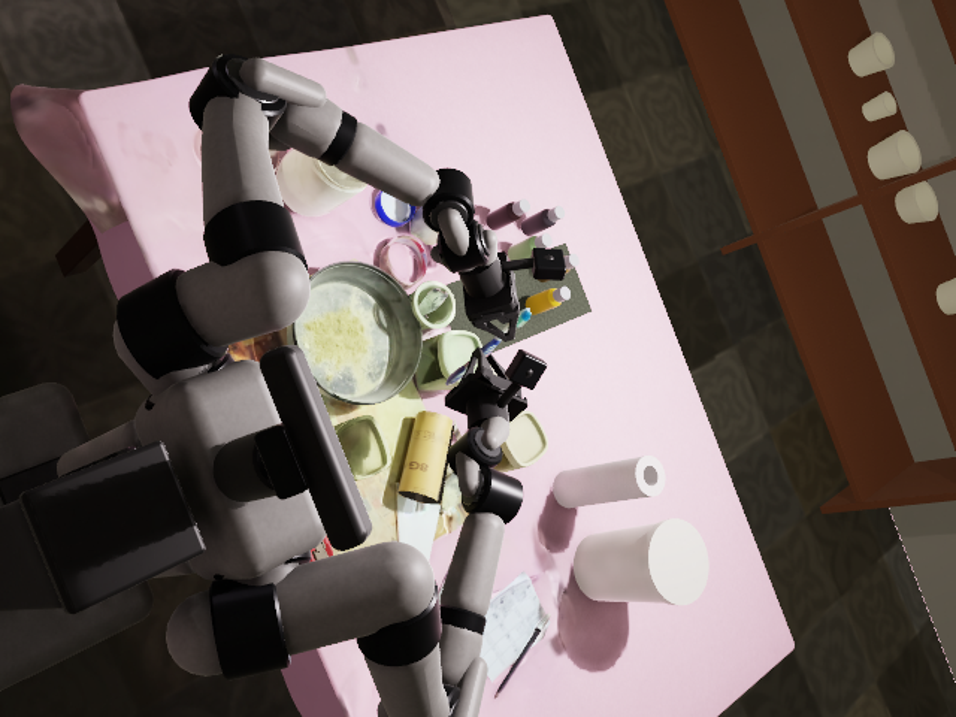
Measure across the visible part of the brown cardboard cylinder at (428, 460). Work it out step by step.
Actual size ≈ 14.8 cm
Edge pixels: (418, 501), (440, 414)
Size in the image = sqrt((440 - 418)^2 + (501 - 414)^2) = 90 px
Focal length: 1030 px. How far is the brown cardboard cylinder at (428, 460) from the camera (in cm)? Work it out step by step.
Distance from the camera = focal length * actual size / size in the image = 1030 * 14.8 / 90 = 169.4 cm
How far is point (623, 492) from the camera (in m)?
1.72
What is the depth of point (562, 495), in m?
1.83
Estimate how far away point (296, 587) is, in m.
0.98
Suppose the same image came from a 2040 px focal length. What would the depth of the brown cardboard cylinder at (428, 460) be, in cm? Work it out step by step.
Distance from the camera = focal length * actual size / size in the image = 2040 * 14.8 / 90 = 335.5 cm
